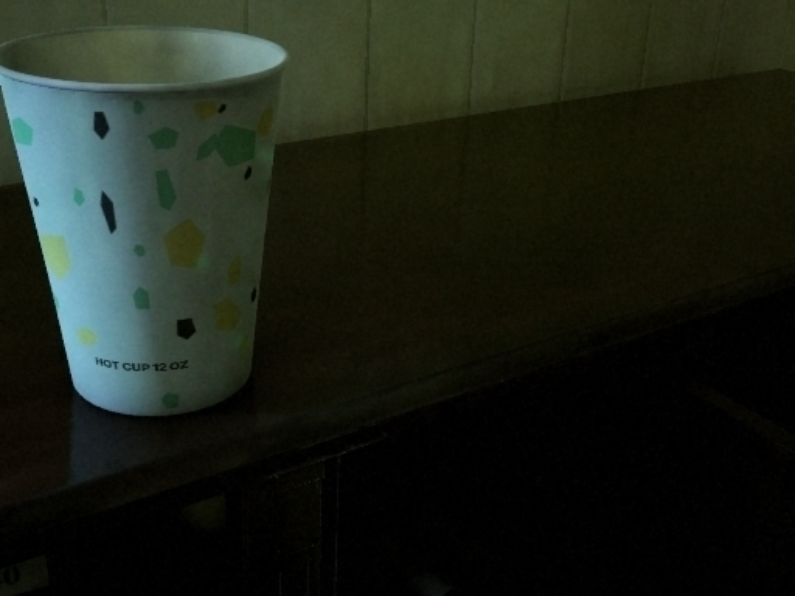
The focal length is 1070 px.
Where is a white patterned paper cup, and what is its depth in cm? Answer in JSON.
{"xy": [183, 256], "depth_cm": 31.9}
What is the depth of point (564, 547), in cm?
54.8
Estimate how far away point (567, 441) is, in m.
0.528
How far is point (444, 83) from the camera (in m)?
0.702
